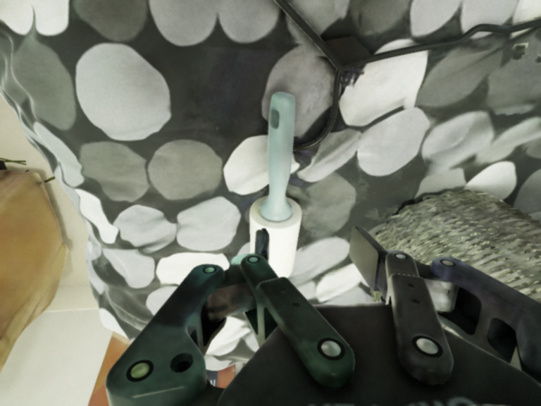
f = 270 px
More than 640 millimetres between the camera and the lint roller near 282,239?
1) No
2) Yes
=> 1)
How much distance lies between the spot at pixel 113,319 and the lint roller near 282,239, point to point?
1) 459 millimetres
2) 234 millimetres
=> 1)
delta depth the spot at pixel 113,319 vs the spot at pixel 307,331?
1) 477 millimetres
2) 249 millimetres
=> 1)
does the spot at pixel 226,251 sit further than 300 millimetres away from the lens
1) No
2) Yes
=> 2)
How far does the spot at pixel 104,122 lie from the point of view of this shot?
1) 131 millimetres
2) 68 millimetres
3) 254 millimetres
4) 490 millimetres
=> 3)
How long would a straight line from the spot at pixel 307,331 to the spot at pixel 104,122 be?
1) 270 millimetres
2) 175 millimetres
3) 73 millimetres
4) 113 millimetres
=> 1)
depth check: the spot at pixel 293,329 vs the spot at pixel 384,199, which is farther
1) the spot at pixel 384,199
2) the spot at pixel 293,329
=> 1)
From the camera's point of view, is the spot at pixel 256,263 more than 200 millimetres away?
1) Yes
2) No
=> 2)
